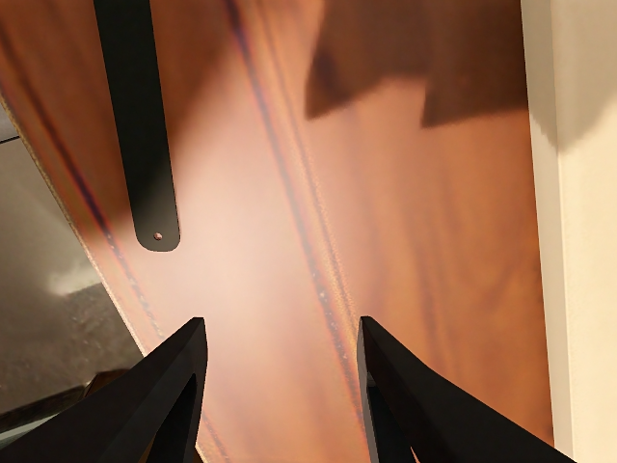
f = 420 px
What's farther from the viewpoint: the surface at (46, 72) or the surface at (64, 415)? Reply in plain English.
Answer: The more distant is the surface at (46, 72).
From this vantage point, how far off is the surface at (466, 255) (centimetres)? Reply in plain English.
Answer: Roughly 19.3 cm from the viewpoint.
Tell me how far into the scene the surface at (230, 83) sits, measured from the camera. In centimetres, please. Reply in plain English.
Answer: 16.5 cm from the camera.
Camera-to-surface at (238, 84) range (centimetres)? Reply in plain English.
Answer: Close to 16.5 cm.
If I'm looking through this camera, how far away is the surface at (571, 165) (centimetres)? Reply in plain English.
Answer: Around 15.1 cm.
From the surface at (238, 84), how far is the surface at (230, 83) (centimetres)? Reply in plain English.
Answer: 0.3 cm
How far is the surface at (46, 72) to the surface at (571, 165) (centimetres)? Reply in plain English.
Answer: 20.3 cm or so.
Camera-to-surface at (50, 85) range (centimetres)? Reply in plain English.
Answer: That's 16.7 cm.
